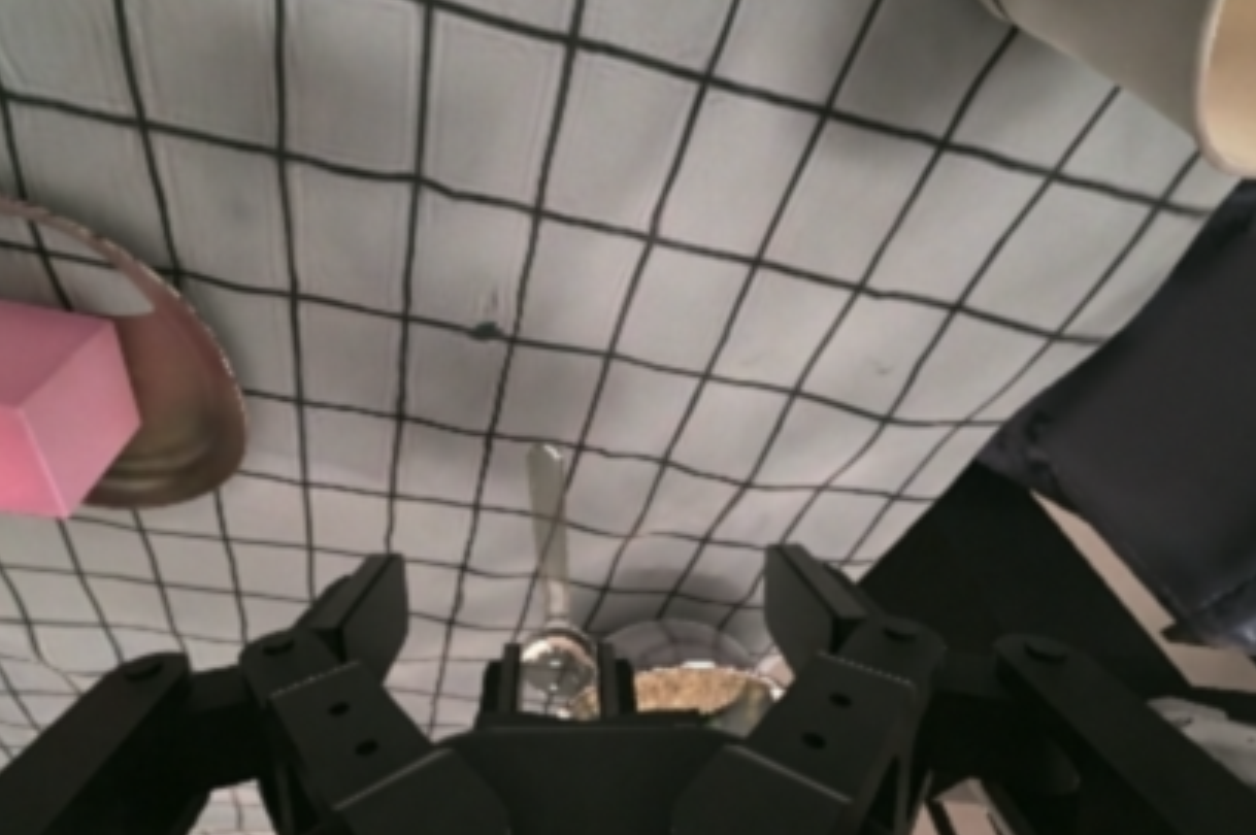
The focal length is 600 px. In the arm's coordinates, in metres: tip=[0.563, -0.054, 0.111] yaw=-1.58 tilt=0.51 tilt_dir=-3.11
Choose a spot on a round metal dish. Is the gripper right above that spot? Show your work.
Round metal dish: at (177, 357)
Spot straight below the gripper: (572, 350)
Gap right in the image ≈ -0.146 m
Gap up in the image ≈ 0.005 m
Image right, in the arm's axes = (cos(yaw), sin(yaw)) = (cos(-1.58), sin(-1.58)) = (-0.009, -1.000)
Image up, in the arm's axes = (-sin(yaw), cos(yaw)) = (1.000, -0.009)
Move = gap right × image right + gap up × image up = -0.146 × (-0.009, -1.000) + 0.005 × (1.000, -0.009) = (0.006, 0.146) m
Target = tip + move = (0.563, -0.054) + (0.006, 0.146) = (0.569, 0.092) m
Distance to move = √(0.006² + 0.146²) = 0.146 m
Lined up (within 0.02 m)? 0.146 ≥ 0.02, so no
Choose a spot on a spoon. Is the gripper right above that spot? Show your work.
Spoon: at (567, 654)
Spot straight below the gripper: (572, 350)
Gap right in the image ≈ -0.006 m
Gap up in the image ≈ -0.099 m
Image right, in the arm's axes = (cos(yaw), sin(yaw)) = (cos(-1.58), sin(-1.58)) = (-0.009, -1.000)
Image up, in the arm's axes = (-sin(yaw), cos(yaw)) = (1.000, -0.009)
Move = gap right × image right + gap up × image up = -0.006 × (-0.009, -1.000) + (-0.099) × (1.000, -0.009) = (-0.099, 0.007) m
Target = tip + move = (0.563, -0.054) + (-0.099, 0.007) = (0.464, -0.047) m
Distance to move = √((-0.099)² + 0.007²) = 0.099 m
Lined up (within 0.02 m)? 0.099 ≥ 0.02, so no
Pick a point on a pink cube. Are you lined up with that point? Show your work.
Pink cube: at (26, 409)
Spot straight below the gripper: (572, 350)
Gap right in the image ≈ -0.161 m
Gap up in the image ≈ 0.020 m, ignoring height (the point only appears below the landing spot because of the viewpoint)
Image right, in the arm's axes = (cos(yaw), sin(yaw)) = (cos(-1.58), sin(-1.58)) = (-0.009, -1.000)
Image up, in the arm's axes = (-sin(yaw), cos(yaw)) = (1.000, -0.009)
Move = gap right × image right + gap up × image up = -0.161 × (-0.009, -1.000) + 0.020 × (1.000, -0.009) = (0.021, 0.161) m
Target = tip + move = (0.563, -0.054) + (0.021, 0.161) = (0.584, 0.107) m
Distance to move = √(0.021² + 0.161²) = 0.162 m
Lined up (within 0.02 m)? 0.162 ≥ 0.02, so no
